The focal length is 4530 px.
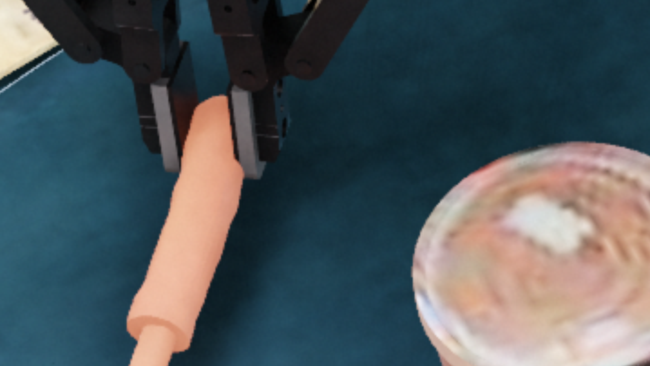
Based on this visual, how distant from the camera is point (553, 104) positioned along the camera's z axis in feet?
4.672

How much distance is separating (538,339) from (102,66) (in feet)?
0.784

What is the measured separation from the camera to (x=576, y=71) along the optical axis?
1432mm

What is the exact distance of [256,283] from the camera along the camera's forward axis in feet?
4.569

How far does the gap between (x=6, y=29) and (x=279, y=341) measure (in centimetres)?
15.9

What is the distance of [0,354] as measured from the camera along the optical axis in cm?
138.8

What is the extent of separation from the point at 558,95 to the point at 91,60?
0.154 m

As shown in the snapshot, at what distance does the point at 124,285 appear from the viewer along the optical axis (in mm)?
1399

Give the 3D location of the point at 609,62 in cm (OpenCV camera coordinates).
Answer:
(9.0, -3.8, 143.2)

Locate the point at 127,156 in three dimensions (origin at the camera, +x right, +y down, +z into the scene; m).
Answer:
(-0.062, -0.008, 1.433)

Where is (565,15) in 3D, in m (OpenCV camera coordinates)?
(0.077, -0.054, 1.448)

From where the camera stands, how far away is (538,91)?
56.23 inches

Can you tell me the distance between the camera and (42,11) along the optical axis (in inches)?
53.75

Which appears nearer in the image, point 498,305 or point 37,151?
point 498,305

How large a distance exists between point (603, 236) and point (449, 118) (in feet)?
0.454

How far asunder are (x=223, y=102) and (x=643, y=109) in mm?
132

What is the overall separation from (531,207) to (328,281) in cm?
10.2

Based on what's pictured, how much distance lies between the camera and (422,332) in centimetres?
137.2

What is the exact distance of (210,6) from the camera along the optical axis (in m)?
1.342
